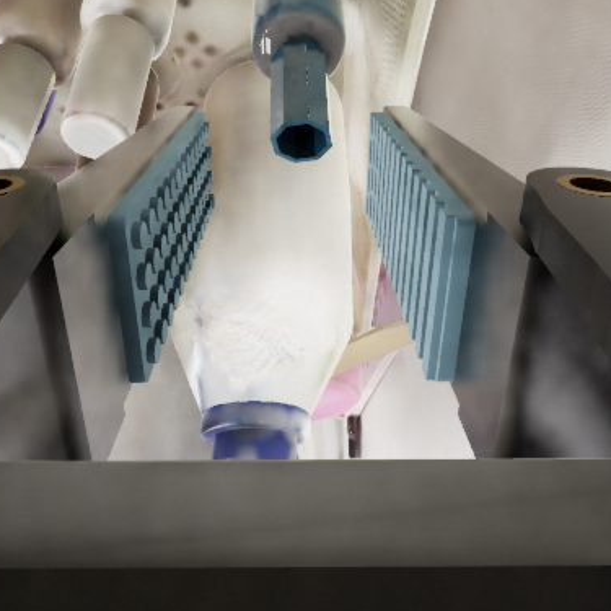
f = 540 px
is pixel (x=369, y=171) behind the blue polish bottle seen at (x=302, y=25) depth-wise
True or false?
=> false
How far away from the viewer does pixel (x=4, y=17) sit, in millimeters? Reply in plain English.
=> I'd say 137 millimeters.
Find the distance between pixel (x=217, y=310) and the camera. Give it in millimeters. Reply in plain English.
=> Close to 153 millimeters.
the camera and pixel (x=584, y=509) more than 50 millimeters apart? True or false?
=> false
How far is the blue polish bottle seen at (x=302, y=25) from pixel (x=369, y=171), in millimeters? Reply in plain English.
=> Around 58 millimeters.
